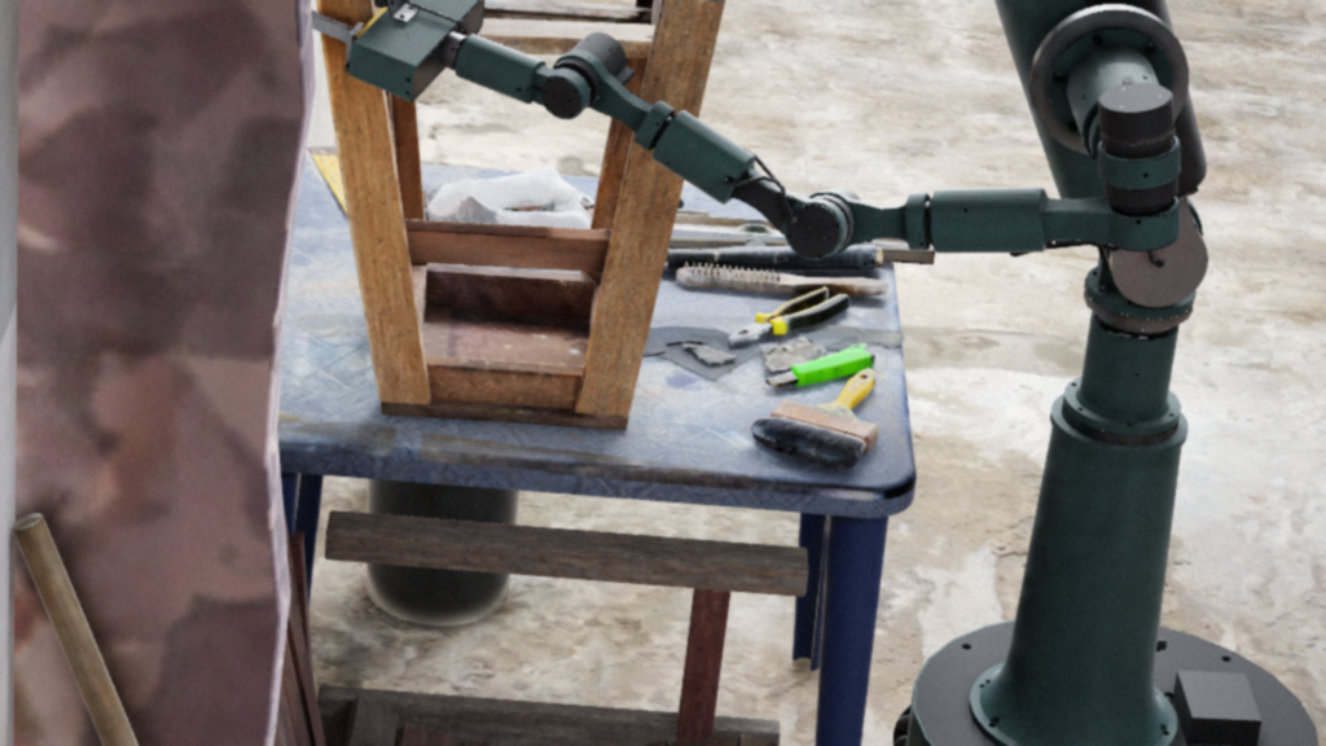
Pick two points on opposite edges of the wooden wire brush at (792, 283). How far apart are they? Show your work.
Real size ~ 25.6 cm
Opposite edges: (676, 272), (886, 292)
Apparent size = sqrt((886 - 676)**2 + (292 - 272)**2) = 211 px
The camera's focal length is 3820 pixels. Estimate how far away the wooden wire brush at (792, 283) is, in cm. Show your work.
Distance from the camera = focal length * real size / apparent size = 3820 * 25.6 / 211 = 463.5 cm
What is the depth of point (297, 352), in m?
4.373
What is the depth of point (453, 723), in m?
4.367
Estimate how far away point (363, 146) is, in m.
4.034
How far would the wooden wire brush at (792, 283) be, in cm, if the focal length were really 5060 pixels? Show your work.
Distance from the camera = focal length * real size / apparent size = 5060 * 25.6 / 211 = 613.9 cm
